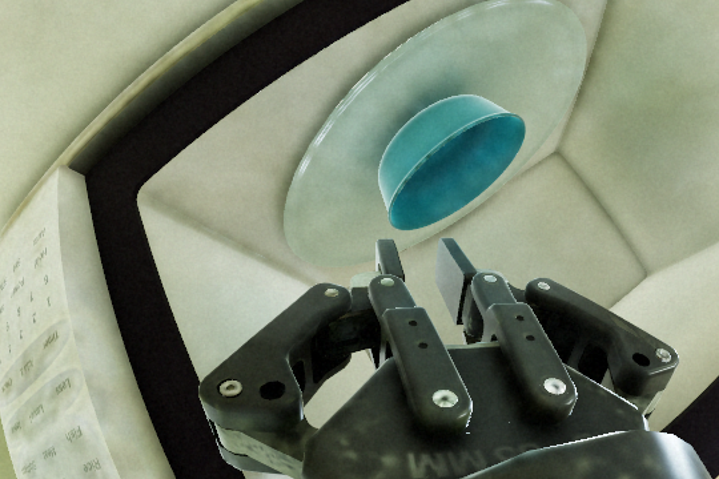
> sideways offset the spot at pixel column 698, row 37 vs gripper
Right: 21.6 centimetres.
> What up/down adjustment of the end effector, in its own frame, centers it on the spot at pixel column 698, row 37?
Up: 15.0 centimetres.
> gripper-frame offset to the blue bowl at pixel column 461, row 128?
Right: 3.4 centimetres, up: 5.3 centimetres and forward: 5.5 centimetres.
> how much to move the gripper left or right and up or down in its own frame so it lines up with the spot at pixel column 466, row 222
Right: 13.4 centimetres and down: 8.7 centimetres.
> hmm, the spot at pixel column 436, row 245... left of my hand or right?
Right.
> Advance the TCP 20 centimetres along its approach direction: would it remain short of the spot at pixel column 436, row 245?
Yes.
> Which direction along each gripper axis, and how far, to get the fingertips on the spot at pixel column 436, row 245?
Right: 9.5 centimetres, down: 11.5 centimetres and forward: 28.7 centimetres.
